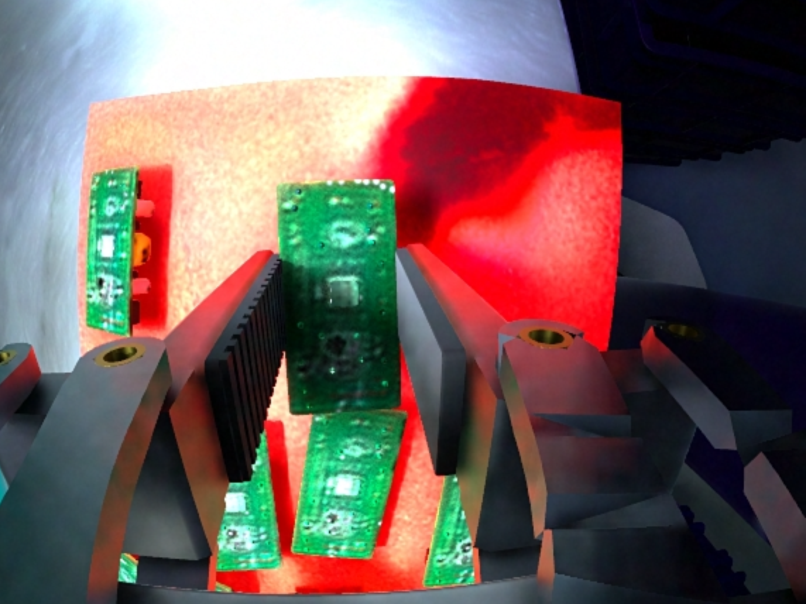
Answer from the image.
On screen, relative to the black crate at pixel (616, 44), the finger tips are lower.
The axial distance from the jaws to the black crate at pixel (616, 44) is 28 cm.
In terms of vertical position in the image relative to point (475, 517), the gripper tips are further up.
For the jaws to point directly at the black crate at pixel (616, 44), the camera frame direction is up.
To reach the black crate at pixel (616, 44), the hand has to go right.
